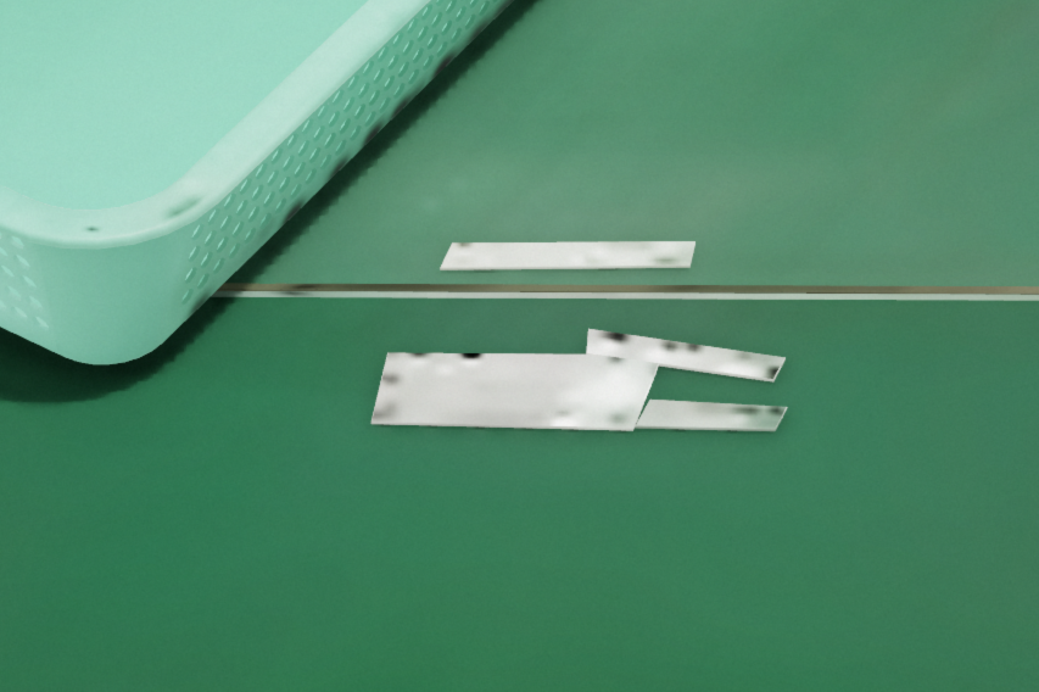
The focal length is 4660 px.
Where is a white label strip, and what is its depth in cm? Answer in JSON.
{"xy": [545, 401], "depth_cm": 175.9}
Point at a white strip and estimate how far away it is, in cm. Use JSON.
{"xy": [496, 254], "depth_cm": 181.9}
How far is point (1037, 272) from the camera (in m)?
1.81
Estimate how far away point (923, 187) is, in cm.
185.0
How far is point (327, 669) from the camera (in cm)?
166.3
